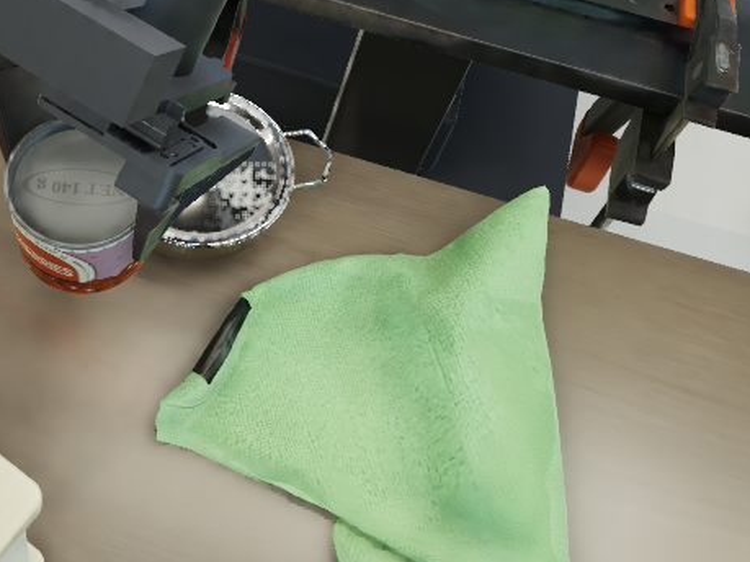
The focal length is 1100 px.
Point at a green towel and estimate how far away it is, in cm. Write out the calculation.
Pixel: (441, 394)
Opposite edges: (181, 446), (557, 414)
Apparent span = √((557 − 181)² + (446 − 414)²) = 377 px
Physical span ≈ 18.4 cm
Distance = focal length × physical span ÷ apparent span = 1100 × 18.4 ÷ 377 = 53.7 cm
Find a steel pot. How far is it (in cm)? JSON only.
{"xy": [180, 254], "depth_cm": 56.9}
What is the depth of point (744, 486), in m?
0.555
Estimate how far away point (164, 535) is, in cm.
50.4
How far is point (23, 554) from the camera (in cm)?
45.1
